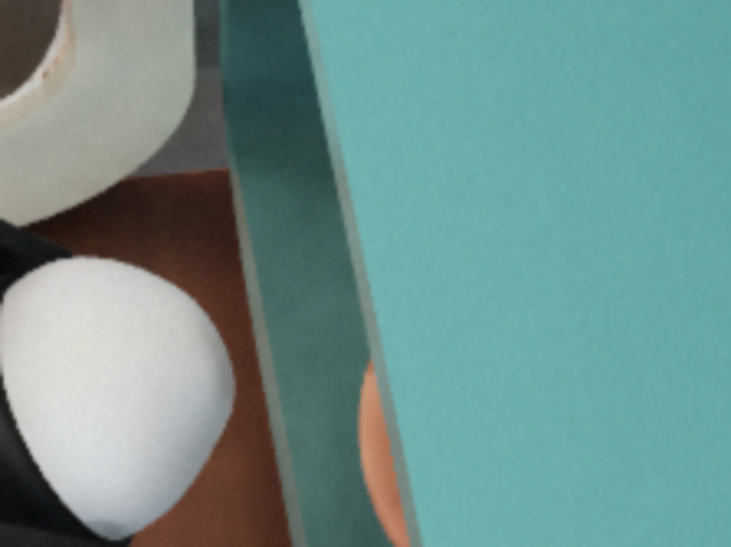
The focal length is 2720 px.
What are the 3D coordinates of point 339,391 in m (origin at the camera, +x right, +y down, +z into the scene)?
(-0.004, 0.019, 0.442)

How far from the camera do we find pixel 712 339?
0.310 meters

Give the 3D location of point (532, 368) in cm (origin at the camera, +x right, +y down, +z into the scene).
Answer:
(1.9, 1.1, 30.7)

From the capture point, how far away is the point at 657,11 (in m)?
0.331

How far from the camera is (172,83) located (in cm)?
45.3

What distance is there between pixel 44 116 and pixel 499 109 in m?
0.147

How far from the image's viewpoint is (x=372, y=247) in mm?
313

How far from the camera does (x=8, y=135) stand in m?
0.455

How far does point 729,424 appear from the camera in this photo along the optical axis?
0.305 metres

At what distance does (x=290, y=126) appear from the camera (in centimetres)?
46.5

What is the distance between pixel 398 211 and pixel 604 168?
0.082ft

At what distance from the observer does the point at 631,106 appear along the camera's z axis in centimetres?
32.4

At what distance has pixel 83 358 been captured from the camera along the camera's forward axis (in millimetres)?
352

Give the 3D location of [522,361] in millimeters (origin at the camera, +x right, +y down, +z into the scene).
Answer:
(18, 10, 307)
